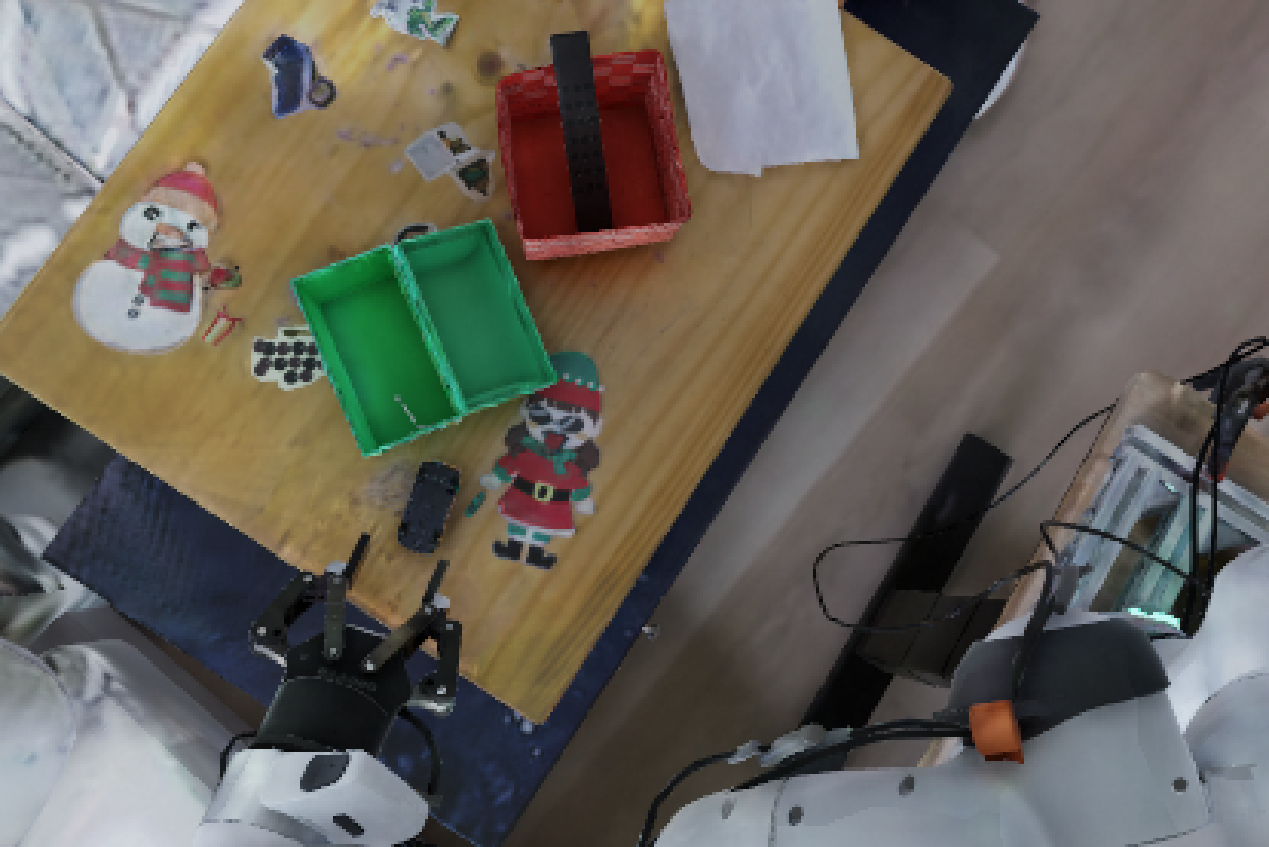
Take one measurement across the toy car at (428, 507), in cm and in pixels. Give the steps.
Physical size ~ 7.1 cm
Opposite edges: (413, 553), (444, 461)
Size in the image = sqrt((444 - 413)**2 + (553 - 461)**2) = 97 px
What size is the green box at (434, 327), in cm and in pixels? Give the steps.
Physical size ~ 15.5 cm
Opposite edges: (324, 371), (520, 293)
Size in the image = sqrt((520 - 324)**2 + (371 - 293)**2) = 211 px
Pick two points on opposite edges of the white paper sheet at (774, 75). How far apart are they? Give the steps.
Physical size ~ 13.3 cm
Opposite edges: (685, 91), (846, 64)
Size in the image = sqrt((846 - 685)**2 + (91 - 64)**2) = 163 px
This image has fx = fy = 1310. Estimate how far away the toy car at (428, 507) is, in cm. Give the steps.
Distance from the camera = focal length * physical size / size in the image = 1310 * 7.1 / 97 = 95.9 cm
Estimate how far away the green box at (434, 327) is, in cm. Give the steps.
Distance from the camera = focal length * physical size / size in the image = 1310 * 15.5 / 211 = 96.2 cm
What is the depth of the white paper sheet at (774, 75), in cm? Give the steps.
Distance from the camera = focal length * physical size / size in the image = 1310 * 13.3 / 163 = 106.9 cm
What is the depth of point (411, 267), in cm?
97.4
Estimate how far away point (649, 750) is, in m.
1.882
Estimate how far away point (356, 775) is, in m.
0.732
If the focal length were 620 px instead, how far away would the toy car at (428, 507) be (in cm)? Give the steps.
Distance from the camera = focal length * physical size / size in the image = 620 * 7.1 / 97 = 45.4 cm
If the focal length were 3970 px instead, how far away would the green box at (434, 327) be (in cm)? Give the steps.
Distance from the camera = focal length * physical size / size in the image = 3970 * 15.5 / 211 = 291.6 cm
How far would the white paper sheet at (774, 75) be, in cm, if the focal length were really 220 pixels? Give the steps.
Distance from the camera = focal length * physical size / size in the image = 220 * 13.3 / 163 = 18.0 cm
